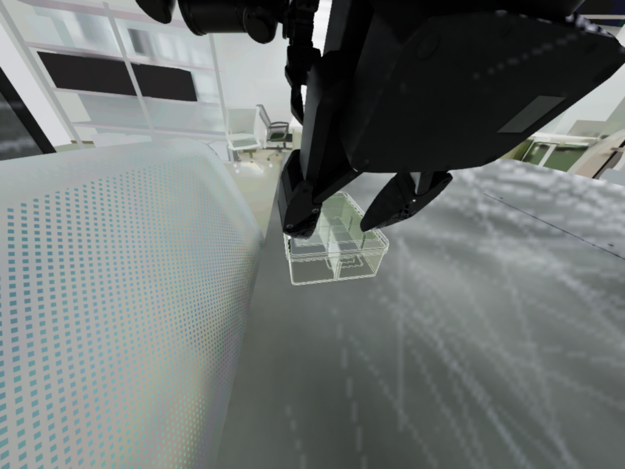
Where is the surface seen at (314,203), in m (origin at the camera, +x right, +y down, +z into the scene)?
(0.001, -0.020, 0.121)

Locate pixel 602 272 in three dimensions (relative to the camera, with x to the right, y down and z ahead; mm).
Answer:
(418, 55, 274)

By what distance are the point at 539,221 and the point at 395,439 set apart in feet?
1.736

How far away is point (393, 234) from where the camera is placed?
332 millimetres

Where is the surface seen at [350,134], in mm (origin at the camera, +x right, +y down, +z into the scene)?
(13, -36, 68)

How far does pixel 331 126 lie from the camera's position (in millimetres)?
81

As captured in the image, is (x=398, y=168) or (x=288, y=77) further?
(x=288, y=77)

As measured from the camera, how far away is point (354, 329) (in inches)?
7.34

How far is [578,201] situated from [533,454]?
0.728 meters

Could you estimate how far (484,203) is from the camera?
1.539ft

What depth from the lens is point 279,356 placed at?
0.537ft

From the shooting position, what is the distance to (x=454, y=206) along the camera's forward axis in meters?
0.445

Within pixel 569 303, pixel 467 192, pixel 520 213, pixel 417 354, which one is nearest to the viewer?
pixel 417 354

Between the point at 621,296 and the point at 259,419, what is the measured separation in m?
0.439

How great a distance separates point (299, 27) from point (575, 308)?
2.175 ft

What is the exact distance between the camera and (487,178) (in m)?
0.658

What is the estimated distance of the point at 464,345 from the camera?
0.178m

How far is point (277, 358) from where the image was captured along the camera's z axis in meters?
0.162

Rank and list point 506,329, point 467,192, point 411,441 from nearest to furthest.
point 411,441
point 506,329
point 467,192

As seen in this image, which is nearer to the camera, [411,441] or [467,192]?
[411,441]

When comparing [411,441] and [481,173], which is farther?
[481,173]

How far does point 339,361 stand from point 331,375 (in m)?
0.013

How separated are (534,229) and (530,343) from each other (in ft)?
1.025
